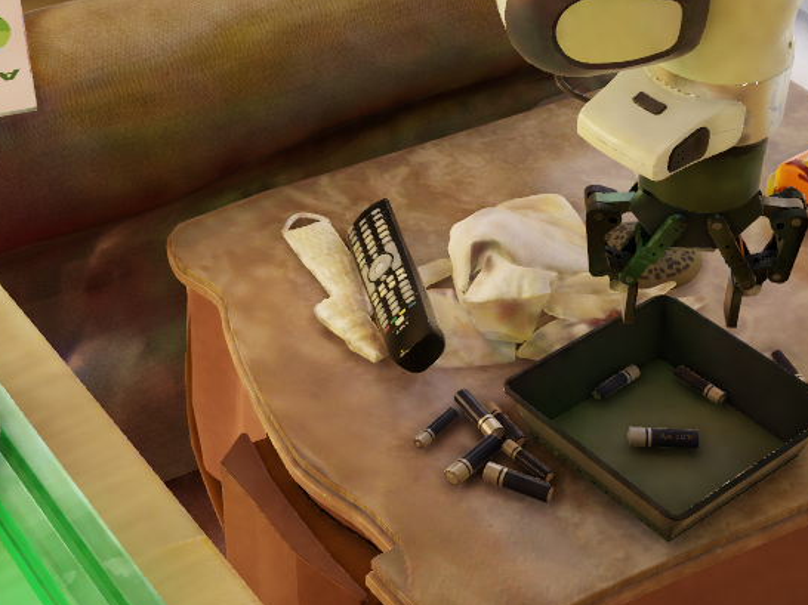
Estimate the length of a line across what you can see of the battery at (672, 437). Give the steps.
Real span ≈ 5.0 cm
Opposite edges: (627, 437), (698, 437)
Apparent span = 698 − 627 = 71 px
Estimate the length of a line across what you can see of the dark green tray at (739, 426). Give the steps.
Real span ≈ 16.8 cm
Opposite edges: (578, 337), (761, 480)
Apparent span = √((761 − 578)² + (480 − 337)²) = 232 px
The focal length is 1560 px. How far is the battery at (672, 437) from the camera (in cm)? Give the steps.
Distance = focal length × real span / apparent span = 1560 × 5.0 / 71 = 109.9 cm
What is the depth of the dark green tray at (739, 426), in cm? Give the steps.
Distance = focal length × real span / apparent span = 1560 × 16.8 / 232 = 113.0 cm
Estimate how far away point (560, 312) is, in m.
1.207
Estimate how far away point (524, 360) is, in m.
1.232
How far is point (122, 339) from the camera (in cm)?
169.1
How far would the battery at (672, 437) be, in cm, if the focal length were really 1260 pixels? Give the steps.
Distance = focal length × real span / apparent span = 1260 × 5.0 / 71 = 88.7 cm
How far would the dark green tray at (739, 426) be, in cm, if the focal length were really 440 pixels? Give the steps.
Distance = focal length × real span / apparent span = 440 × 16.8 / 232 = 31.9 cm
